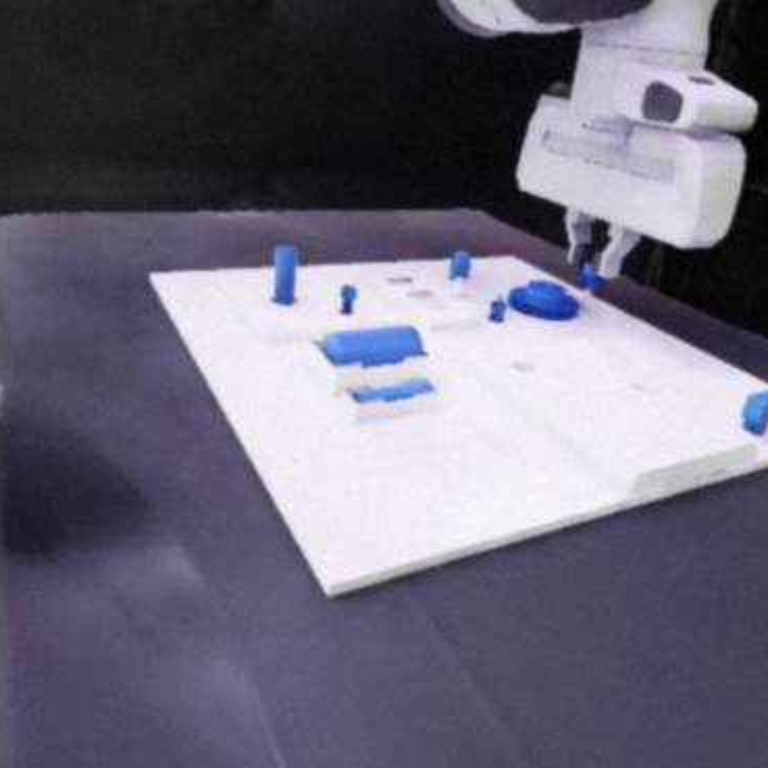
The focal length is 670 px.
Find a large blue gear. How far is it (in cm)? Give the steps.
Pixel: (548, 294)
Opposite edges: (508, 296), (580, 304)
Apparent size = sqrt((580 - 508)**2 + (304 - 296)**2) = 72 px
Real size ~ 6.3 cm
Distance = focal length * real size / apparent size = 670 * 6.3 / 72 = 58.6 cm
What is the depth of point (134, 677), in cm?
22.7
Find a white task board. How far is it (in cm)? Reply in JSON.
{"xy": [352, 483], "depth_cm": 32.7}
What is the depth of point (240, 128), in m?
1.185
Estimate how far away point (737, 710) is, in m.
0.241
